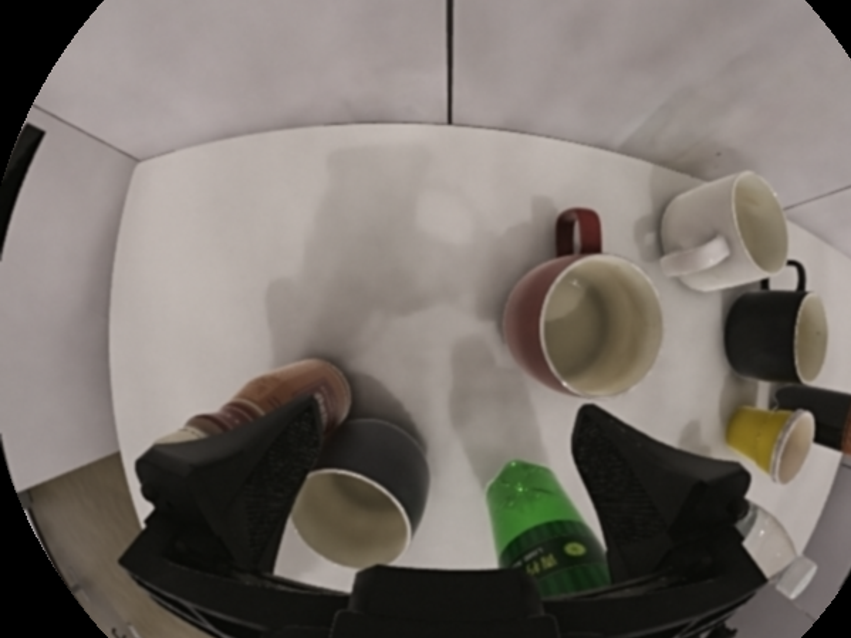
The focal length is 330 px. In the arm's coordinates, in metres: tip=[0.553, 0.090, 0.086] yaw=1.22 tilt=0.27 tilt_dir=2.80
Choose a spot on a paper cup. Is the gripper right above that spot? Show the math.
Paper cup: pixel (800, 439)
Going straight down, the gripper lands at: (449, 369)
Offset right in the picture ~ 0.353 m
Offset up in the picture ~ -0.072 m
Picture right, in the arm's axes = (cos(yaw), sin(yaw)) = (cos(1.22), sin(1.22)) = (0.344, 0.939)
Picture up, in the arm's axes = (-sin(yaw), cos(yaw)) = (-0.939, 0.344)
Move = offset right * picture right + offset up * picture up = 0.353 * (0.344, 0.939) + (-0.072) * (-0.939, 0.344) = (0.189, 0.307) m
New position = tip + move = (0.553, 0.090) + (0.189, 0.307) = (0.742, 0.397) m
Length of the move = sqrt(0.189**2 + 0.307**2) = 0.361 m
Lined up (within 0.02 m)? 0.361 >= 0.02, so no
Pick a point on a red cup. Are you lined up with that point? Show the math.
Red cup: pixel (563, 330)
Going straight down, the gripper lands at: (449, 369)
Offset right in the picture ~ 0.087 m
Offset up in the picture ~ 0.033 m
Picture right, in the arm's axes = (cos(yaw), sin(yaw)) = (cos(1.22), sin(1.22)) = (0.344, 0.939)
Picture up, in the arm's axes = (-sin(yaw), cos(yaw)) = (-0.939, 0.344)
Move = offset right * picture right + offset up * picture up = 0.087 * (0.344, 0.939) + 0.033 * (-0.939, 0.344) = (-0.001, 0.093) m
New position = tip + move = (0.553, 0.090) + (-0.001, 0.093) = (0.552, 0.183) m
Length of the move = sqrt((-0.001)**2 + 0.093**2) = 0.093 m
Lined up (within 0.02 m)? 0.093 >= 0.02, so no
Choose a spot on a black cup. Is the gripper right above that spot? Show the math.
Black cup: pixel (772, 345)
Going straight down, the gripper lands at: (449, 369)
Offset right in the picture ~ 0.273 m
Offset up in the picture ~ 0.024 m
Picture right, in the arm's axes = (cos(yaw), sin(yaw)) = (cos(1.22), sin(1.22)) = (0.344, 0.939)
Picture up, in the arm's axes = (-sin(yaw), cos(yaw)) = (-0.939, 0.344)
Move = offset right * picture right + offset up * picture up = 0.273 * (0.344, 0.939) + 0.024 * (-0.939, 0.344) = (0.071, 0.265) m
New position = tip + move = (0.553, 0.090) + (0.071, 0.265) = (0.624, 0.355) m
Length of the move = sqrt(0.071**2 + 0.265**2) = 0.274 m
Lined up (within 0.02 m)? 0.274 >= 0.02, so no
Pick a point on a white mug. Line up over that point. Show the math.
White mug: pixel (712, 236)
Going straight down, the gripper lands at: (449, 369)
Offset right in the picture ~ 0.189 m
Offset up in the picture ~ 0.105 m
Picture right, in the arm's axes = (cos(yaw), sin(yaw)) = (cos(1.22), sin(1.22)) = (0.344, 0.939)
Picture up, in the arm's axes = (-sin(yaw), cos(yaw)) = (-0.939, 0.344)
Move = offset right * picture right + offset up * picture up = 0.189 * (0.344, 0.939) + 0.105 * (-0.939, 0.344) = (-0.034, 0.214) m
New position = tip + move = (0.553, 0.090) + (-0.034, 0.214) = (0.519, 0.304) m
Length of the move = sqrt((-0.034)**2 + 0.214**2) = 0.217 m
Lined up before the move (within 0.02 m)? 0.217 >= 0.02, so no
